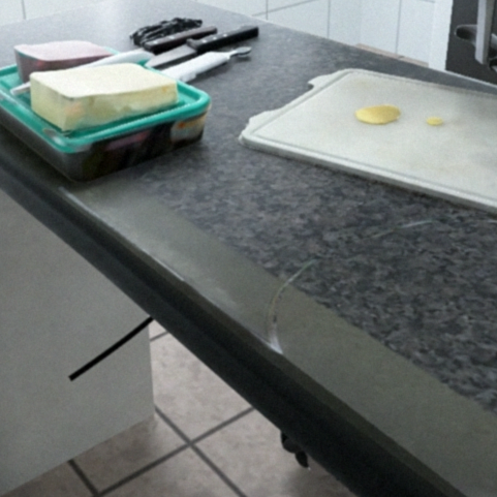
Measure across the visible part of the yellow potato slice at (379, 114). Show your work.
Physical span ≈ 5.3 cm
Edges: (356, 118), (400, 112)
Apparent span = sqrt((400 - 356)^2 + (118 - 112)^2) = 44 px
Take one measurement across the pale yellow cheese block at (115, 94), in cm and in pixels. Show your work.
Physical span ≈ 15.9 cm
Edges: (31, 103), (176, 88)
Apparent span = sqrt((176 - 31)^2 + (103 - 88)^2) = 146 px
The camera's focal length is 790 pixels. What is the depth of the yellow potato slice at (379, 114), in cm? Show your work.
Distance from the camera = focal length * physical span / apparent span = 790 * 5.3 / 44 = 95.2 cm
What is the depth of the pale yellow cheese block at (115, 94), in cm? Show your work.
Distance from the camera = focal length * physical span / apparent span = 790 * 15.9 / 146 = 86.0 cm
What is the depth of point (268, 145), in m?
0.854
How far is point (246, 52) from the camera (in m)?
1.126
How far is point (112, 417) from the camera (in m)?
1.709
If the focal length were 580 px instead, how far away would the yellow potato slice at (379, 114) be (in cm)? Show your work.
Distance from the camera = focal length * physical span / apparent span = 580 * 5.3 / 44 = 69.9 cm
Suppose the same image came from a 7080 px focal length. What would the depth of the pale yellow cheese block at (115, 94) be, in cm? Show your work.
Distance from the camera = focal length * physical span / apparent span = 7080 * 15.9 / 146 = 771.0 cm
